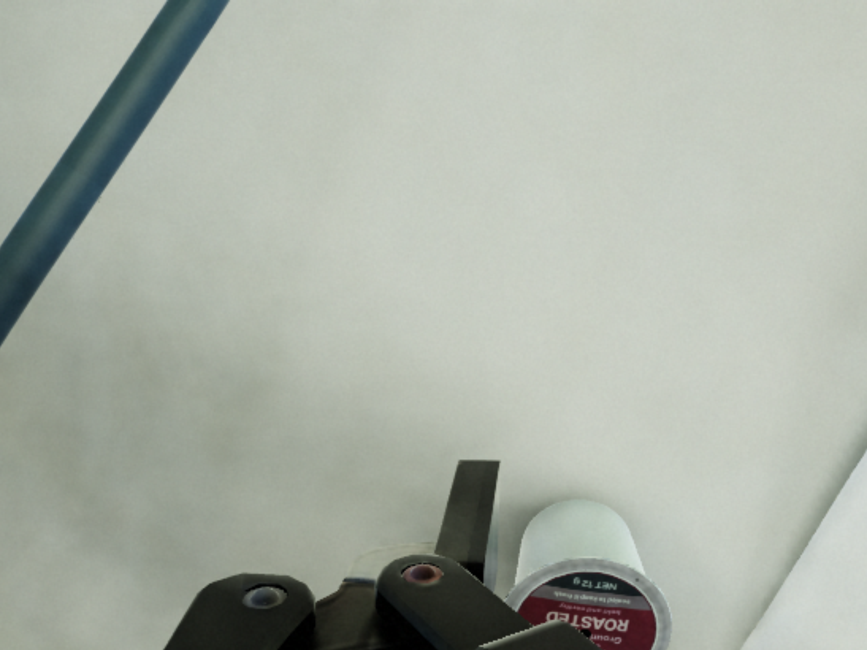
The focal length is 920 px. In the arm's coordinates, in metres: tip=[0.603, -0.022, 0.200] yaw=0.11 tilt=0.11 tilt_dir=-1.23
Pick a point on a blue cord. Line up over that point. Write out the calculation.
Blue cord: at (141, 97)
Spot straight below the gripper: (638, 299)
Gap right in the image: about -0.104 m
Gap up in the image: about 0.064 m
Image right, in the arm's axes = (cos(yaw), sin(yaw)) = (cos(0.11), sin(0.11)) = (0.994, 0.110)
Image up, in the arm's axes = (-sin(yaw), cos(yaw)) = (-0.110, 0.994)
Move = gap right * image right + gap up * image up = -0.104 * (0.994, 0.110) + 0.064 * (-0.110, 0.994) = (-0.110, 0.052) m
New position = tip + move = (0.603, -0.022) + (-0.110, 0.052) = (0.493, 0.030) m
Length of the move = sqrt((-0.110)^2 + 0.052^2) = 0.122 m
Lined up before moving (within 0.02 m)? 0.122 >= 0.02, so no
